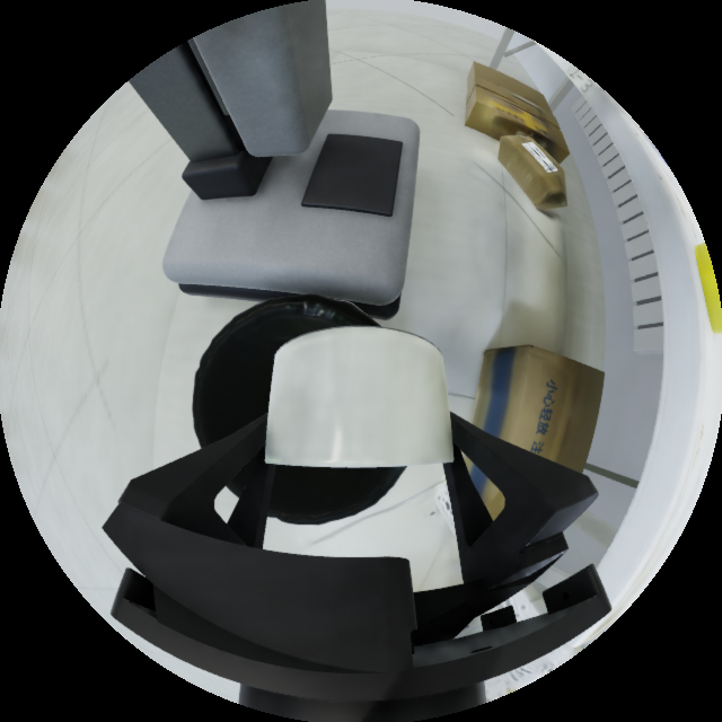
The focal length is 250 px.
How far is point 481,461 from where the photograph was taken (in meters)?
0.072

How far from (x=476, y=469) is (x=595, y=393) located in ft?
1.067

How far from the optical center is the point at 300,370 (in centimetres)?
8.2

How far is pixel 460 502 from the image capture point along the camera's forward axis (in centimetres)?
8.6

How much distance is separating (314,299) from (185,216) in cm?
36.2

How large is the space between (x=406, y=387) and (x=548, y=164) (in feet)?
3.117

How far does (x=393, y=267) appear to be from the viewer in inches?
13.93

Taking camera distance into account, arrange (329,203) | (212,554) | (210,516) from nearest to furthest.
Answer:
(212,554)
(210,516)
(329,203)

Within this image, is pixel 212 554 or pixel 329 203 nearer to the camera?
pixel 212 554

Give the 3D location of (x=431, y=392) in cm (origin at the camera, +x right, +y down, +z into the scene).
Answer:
(2.4, 1.1, 8.3)

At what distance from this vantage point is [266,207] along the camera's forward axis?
348 mm

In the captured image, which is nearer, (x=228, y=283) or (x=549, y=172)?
(x=228, y=283)

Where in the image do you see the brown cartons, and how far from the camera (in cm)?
(509, 122), 46.9 cm

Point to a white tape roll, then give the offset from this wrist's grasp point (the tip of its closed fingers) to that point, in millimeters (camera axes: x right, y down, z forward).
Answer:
[386, 370], offset (9, -26, -38)

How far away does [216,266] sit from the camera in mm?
350

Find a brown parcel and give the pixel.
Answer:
[527,161]

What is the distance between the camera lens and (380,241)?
1.150ft

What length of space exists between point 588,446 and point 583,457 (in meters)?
0.027

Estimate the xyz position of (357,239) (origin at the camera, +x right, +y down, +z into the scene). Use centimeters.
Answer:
(-0.6, -18.3, 35.0)

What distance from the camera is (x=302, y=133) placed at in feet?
0.691
